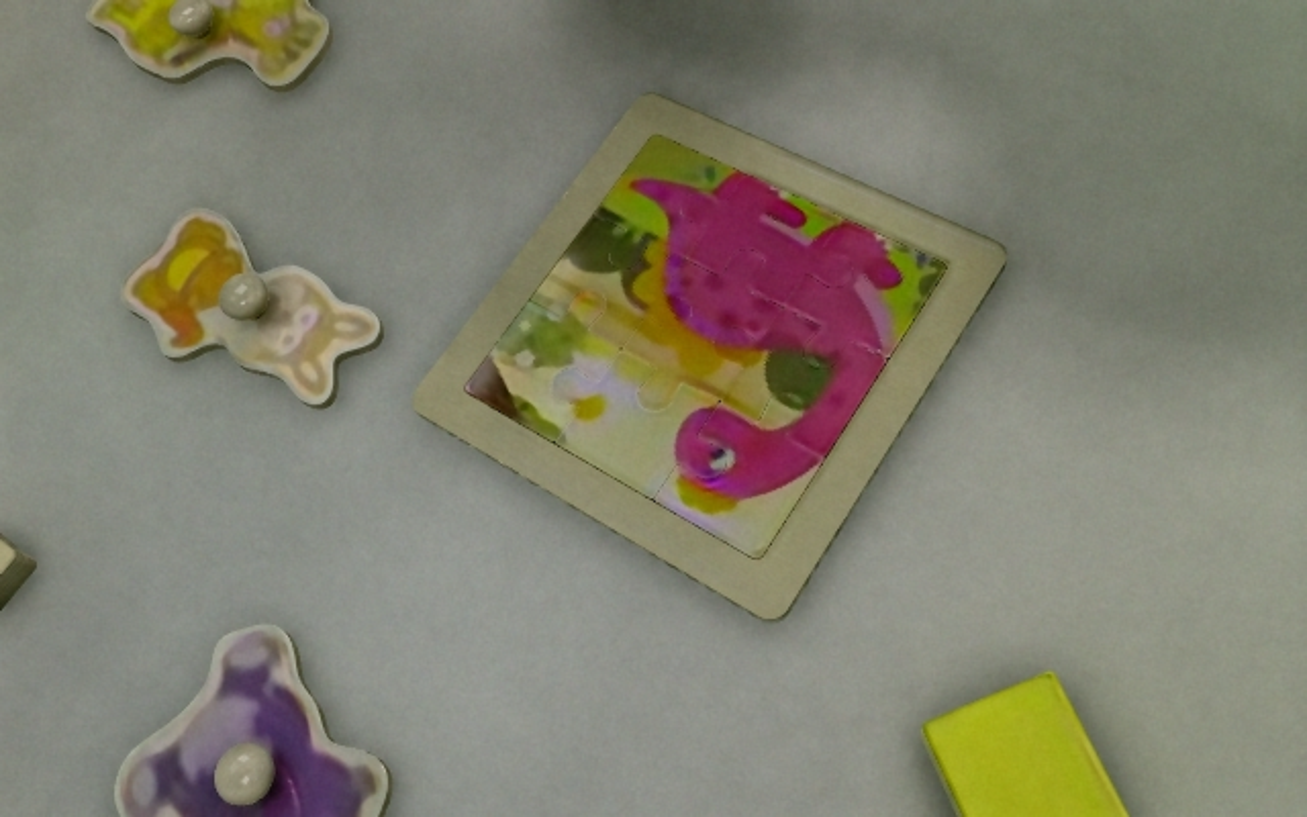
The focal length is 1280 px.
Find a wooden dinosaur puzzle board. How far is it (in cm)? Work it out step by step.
Position in the image: (503, 436)
Opposite edges: (591, 518), (815, 161)
Size in pixels = sqrt((815 - 591)^2 + (518 - 161)^2) = 421 px
Actual size ≈ 11.0 cm
Distance = focal length * actual size / size in pixels = 1280 * 11.0 / 421 = 33.4 cm
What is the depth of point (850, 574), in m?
0.29
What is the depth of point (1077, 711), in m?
0.27
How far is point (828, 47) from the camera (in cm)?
35.2
